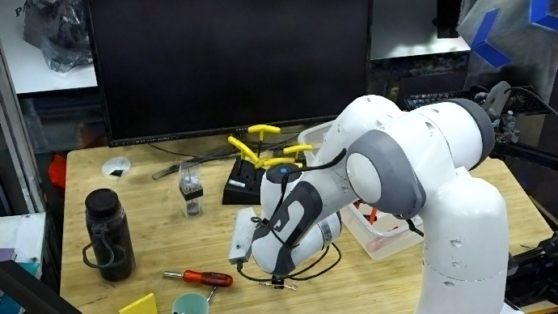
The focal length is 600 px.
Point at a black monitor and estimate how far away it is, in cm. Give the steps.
Position in the image: (248, 27)
Edge pixels: (93, 66), (371, 50)
Apparent span = sqrt((371 - 93)^2 + (66 - 50)^2) = 278 px
True span ≈ 72.1 cm
Distance = focal length * true span / apparent span = 600 * 72.1 / 278 = 155.6 cm
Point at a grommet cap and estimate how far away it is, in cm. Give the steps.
Position in the image: (112, 169)
Edge pixels: (102, 164), (130, 168)
Apparent span = sqrt((130 - 102)^2 + (168 - 164)^2) = 28 px
True span ≈ 7.6 cm
Distance = focal length * true span / apparent span = 600 * 7.6 / 28 = 162.9 cm
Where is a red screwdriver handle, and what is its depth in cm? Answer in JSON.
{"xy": [202, 277], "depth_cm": 135.3}
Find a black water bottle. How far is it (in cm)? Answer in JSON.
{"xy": [116, 253], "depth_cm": 130.0}
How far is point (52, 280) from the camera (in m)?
1.75
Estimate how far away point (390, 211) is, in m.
0.75
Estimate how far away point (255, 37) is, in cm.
154.7
